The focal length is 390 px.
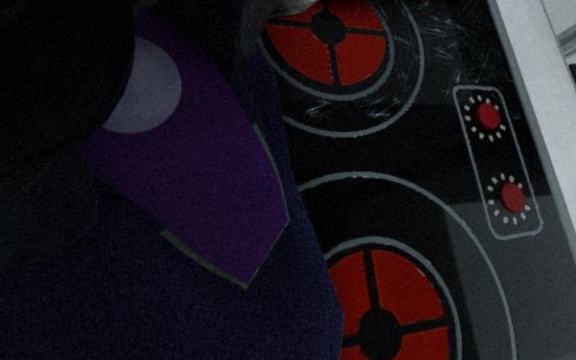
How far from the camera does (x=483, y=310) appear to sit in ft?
0.459

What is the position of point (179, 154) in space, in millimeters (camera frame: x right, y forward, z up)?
(-20, 77, 5)

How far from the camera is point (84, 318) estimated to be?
98 millimetres

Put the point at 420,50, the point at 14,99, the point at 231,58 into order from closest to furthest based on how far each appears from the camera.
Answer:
the point at 14,99
the point at 231,58
the point at 420,50

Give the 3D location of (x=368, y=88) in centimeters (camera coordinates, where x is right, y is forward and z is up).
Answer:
(3.3, 15.0, 3.7)

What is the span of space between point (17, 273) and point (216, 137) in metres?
0.057

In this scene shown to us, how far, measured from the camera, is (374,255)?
13.3cm

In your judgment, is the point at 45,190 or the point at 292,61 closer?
the point at 45,190

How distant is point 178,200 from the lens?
0.252ft

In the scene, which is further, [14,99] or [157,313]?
[157,313]

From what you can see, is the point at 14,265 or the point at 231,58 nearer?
the point at 14,265

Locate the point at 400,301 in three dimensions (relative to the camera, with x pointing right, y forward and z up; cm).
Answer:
(3.8, 13.2, -3.9)

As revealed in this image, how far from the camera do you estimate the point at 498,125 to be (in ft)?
0.542

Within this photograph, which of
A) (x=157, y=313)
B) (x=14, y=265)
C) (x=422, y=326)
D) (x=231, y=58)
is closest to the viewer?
(x=14, y=265)

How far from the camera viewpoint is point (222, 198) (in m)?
0.079

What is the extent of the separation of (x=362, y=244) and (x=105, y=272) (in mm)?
79

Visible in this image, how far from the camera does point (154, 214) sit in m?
0.075

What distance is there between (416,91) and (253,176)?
0.338 feet

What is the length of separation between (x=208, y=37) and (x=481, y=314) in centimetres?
13.0

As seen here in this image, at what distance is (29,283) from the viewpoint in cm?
9.6

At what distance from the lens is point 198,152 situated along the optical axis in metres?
0.078

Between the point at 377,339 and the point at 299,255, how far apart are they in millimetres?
38
